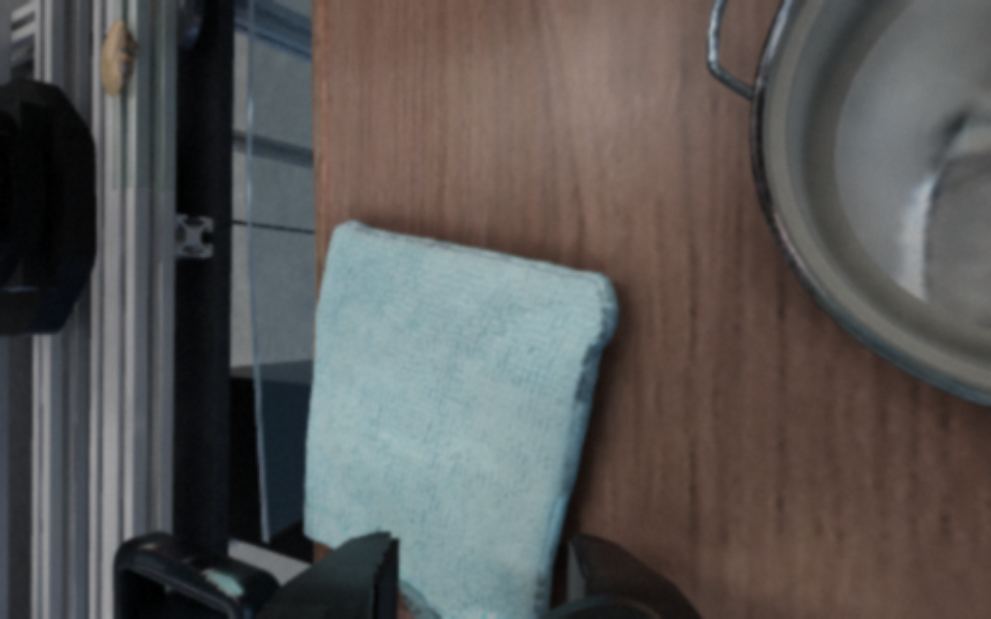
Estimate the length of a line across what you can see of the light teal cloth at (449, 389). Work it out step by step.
Physical size ≈ 11.5 cm
Edge pixels: (404, 604), (480, 249)
Apparent size = √((480 − 404)² + (604 − 249)²) = 363 px
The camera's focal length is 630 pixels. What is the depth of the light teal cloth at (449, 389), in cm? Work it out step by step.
Depth = focal length × physical size ÷ apparent size = 630 × 11.5 ÷ 363 = 20.0 cm
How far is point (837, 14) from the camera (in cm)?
12.1
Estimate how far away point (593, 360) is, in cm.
15.9
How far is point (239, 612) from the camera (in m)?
0.184
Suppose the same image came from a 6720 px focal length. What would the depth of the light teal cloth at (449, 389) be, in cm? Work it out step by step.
Depth = focal length × physical size ÷ apparent size = 6720 × 11.5 ÷ 363 = 212.9 cm
